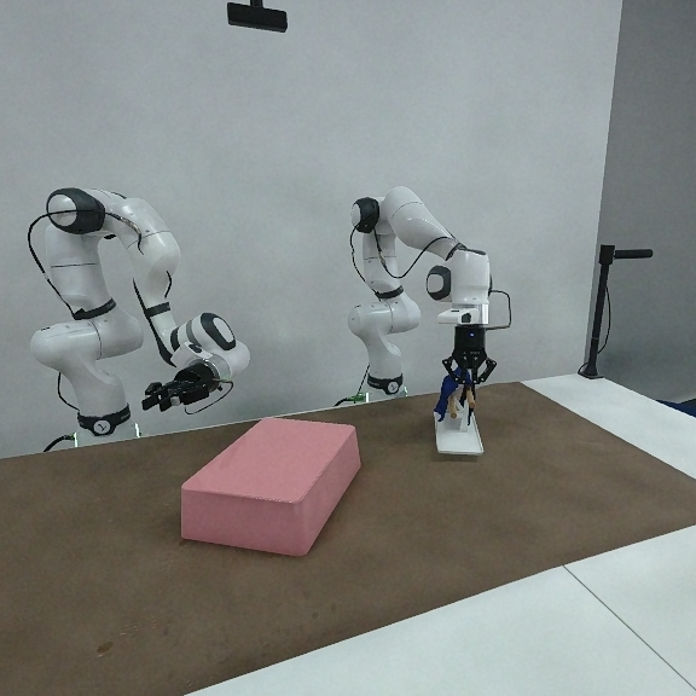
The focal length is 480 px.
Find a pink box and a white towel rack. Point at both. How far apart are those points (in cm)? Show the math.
Pink box: at (261, 477), depth ~ 86.6 cm
White towel rack: at (454, 427), depth ~ 125.8 cm
Offset across the image ~ 38.1 cm
Depth offset = 125.8 - 86.6 = 39.2 cm
Distance = sqrt(offset across the image**2 + depth offset**2) = sqrt(38.1**2 + 39.2**2) = 54.7 cm
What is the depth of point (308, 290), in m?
1.876
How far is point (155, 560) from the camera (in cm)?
80.3
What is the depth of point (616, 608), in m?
0.716
